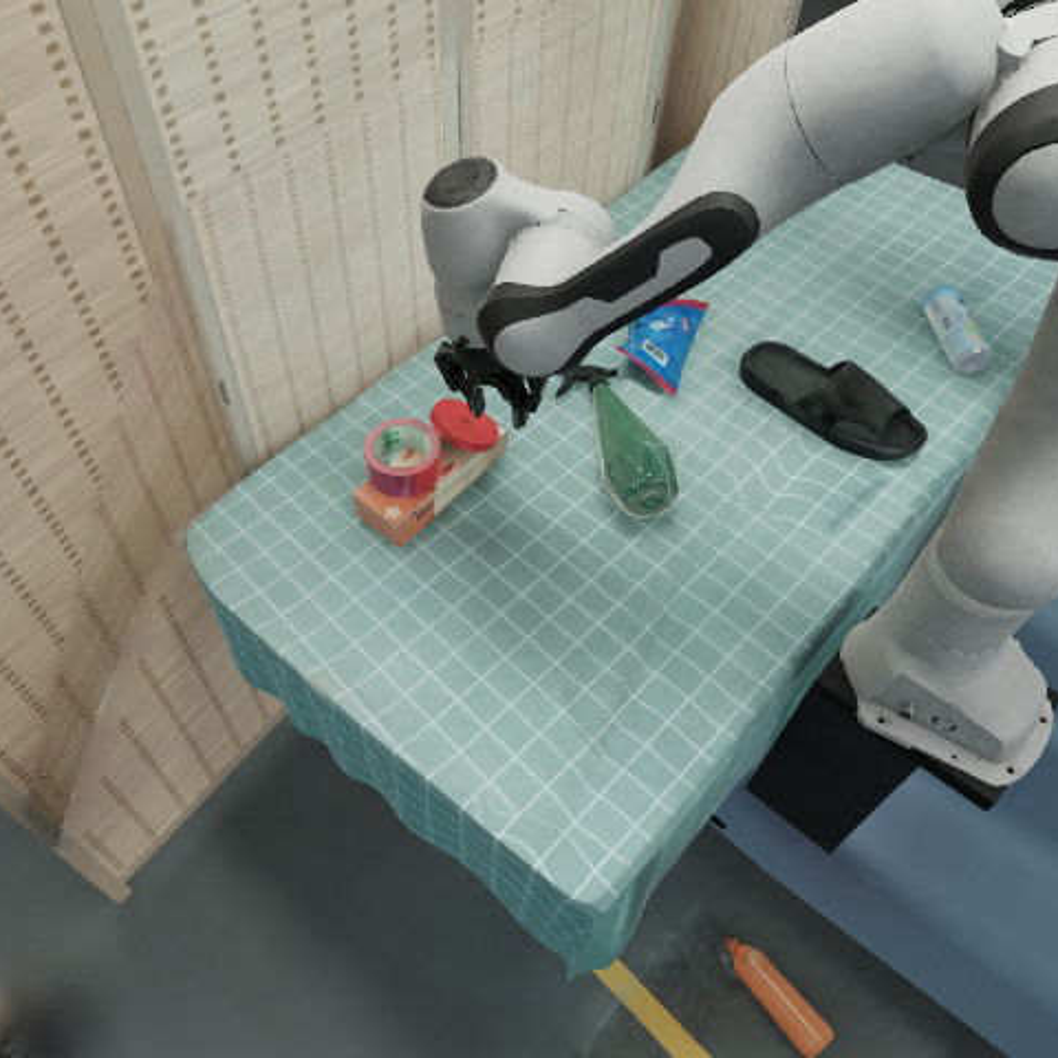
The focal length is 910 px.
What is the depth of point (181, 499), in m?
1.231
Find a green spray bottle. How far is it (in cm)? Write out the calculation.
Pixel: (627, 444)
Opposite edges: (602, 475), (651, 429)
Apparent span = √((651 − 602)² + (475 − 429)²) = 67 px
Physical span ≈ 8.9 cm
Distance = focal length × physical span ÷ apparent span = 910 × 8.9 ÷ 67 = 120.9 cm
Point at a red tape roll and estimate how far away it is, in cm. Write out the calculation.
Pixel: (402, 477)
Opposite edges: (403, 418), (403, 497)
Apparent span = 497 − 418 = 79 px
Physical span ≈ 10.9 cm
Distance = focal length × physical span ÷ apparent span = 910 × 10.9 ÷ 79 = 125.6 cm
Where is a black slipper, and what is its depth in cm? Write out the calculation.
Pixel: (832, 395)
Opposite edges: (753, 344), (914, 451)
Apparent span = √((914 − 753)² + (451 − 344)²) = 193 px
Physical span ≈ 27.2 cm
Distance = focal length × physical span ÷ apparent span = 910 × 27.2 ÷ 193 = 128.2 cm
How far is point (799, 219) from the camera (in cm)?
158.8
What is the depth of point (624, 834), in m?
0.968
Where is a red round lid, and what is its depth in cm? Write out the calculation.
Pixel: (459, 426)
Opposite edges: (432, 408), (495, 444)
Apparent span = √((495 − 432)² + (444 − 408)²) = 73 px
Physical span ≈ 9.7 cm
Distance = focal length × physical span ÷ apparent span = 910 × 9.7 ÷ 73 = 120.9 cm
